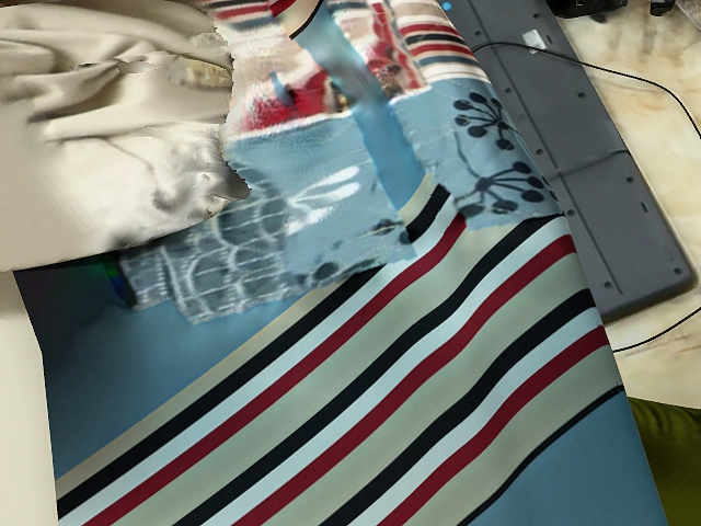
Which is at less depth: the spot at (699, 441) or the spot at (570, 64)?
the spot at (699, 441)
For this image, is the camera closer to the spot at (650, 460) or not, when compared with the spot at (582, 206)? (Y/N)
Y
Straight-line distance, the spot at (650, 460) to the spot at (624, 145)?
0.37 meters
What is the Euclidean distance between the spot at (699, 441) and the spot at (582, 206)?
0.30 meters
Estimate how far from the lens the spot at (516, 29) is.
1.34 meters
Say how far the spot at (555, 146) is from the spot at (516, 29).
0.15 meters
